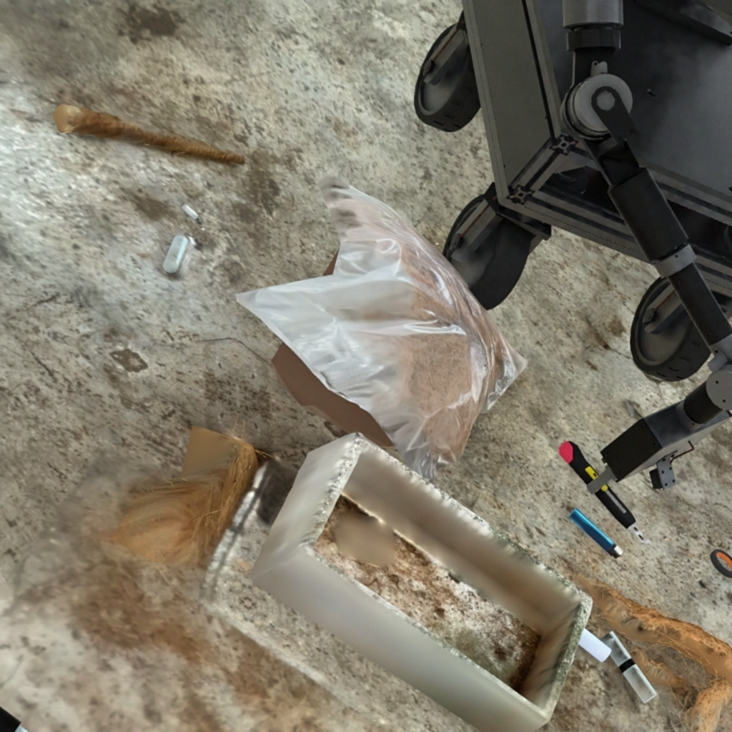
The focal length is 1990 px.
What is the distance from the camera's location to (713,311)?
7.461 feet

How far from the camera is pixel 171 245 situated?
7.788 ft

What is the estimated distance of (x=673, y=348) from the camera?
2672mm

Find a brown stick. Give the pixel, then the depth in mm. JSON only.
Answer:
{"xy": [174, 141], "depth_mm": 2492}

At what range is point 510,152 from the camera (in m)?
2.388

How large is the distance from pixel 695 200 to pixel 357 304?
0.441m

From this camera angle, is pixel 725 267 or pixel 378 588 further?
pixel 725 267

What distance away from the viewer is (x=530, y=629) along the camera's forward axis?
227.8cm

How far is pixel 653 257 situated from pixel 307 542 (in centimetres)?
52.8

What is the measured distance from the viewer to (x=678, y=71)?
2.532 m

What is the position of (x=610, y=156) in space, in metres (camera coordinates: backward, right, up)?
(-2.276, 0.280, 0.239)

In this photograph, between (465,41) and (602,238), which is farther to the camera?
(465,41)

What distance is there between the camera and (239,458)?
218.8 cm

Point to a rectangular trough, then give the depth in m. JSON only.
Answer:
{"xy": [495, 643], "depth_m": 2.231}

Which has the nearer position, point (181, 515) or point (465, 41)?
point (181, 515)

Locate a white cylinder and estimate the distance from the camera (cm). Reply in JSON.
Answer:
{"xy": [627, 670], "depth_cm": 233.5}

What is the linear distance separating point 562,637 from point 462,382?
1.065ft

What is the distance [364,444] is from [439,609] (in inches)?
7.96

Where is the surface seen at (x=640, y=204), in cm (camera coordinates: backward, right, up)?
(-225.8, 31.2, 18.4)

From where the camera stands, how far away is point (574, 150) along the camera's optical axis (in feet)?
7.660
